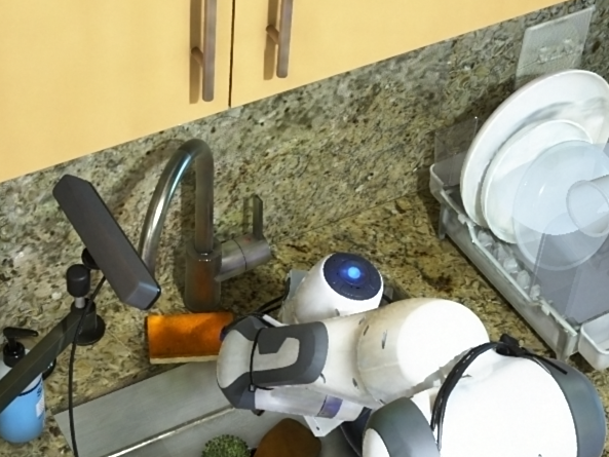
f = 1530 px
Input: what is distance of the wooden spatula seen at (287,451) to the camera
Give it in m. A rough figure will do.
Output: 2.1 metres.
Input: For this image, determine the depth of the faucet spout seen at (203,189). Give it in m. A rough figure will do.
Output: 1.9 metres.
Input: Can you tell how far point (136,445) is from the camera? Give it in m. A rough figure will do.
Output: 2.1 metres.
Input: What's the 3D distance the faucet spout seen at (203,189) to the wooden spatula seen at (287,451)? Give it in m. A rough figure will do.
Output: 0.4 metres.
Input: I need to know: is point (367,251) nearer the camera than point (257,21) is? (Y/N)
Output: N.
Input: How much extra depth does point (579,85) have over point (485,374)? Give it in m. A rough figure will do.
Output: 0.7 metres.
